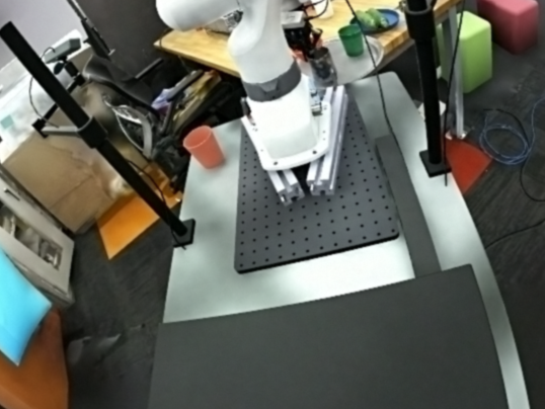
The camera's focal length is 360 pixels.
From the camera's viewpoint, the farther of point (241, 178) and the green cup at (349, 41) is the green cup at (349, 41).
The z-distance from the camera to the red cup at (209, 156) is 33.5 in.
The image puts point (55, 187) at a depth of 83.8 in.
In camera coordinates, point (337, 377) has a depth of 15.4 in.
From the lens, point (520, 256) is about 46.5 in away.
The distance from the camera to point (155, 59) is 83.0 in.
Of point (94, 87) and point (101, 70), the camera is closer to point (101, 70).
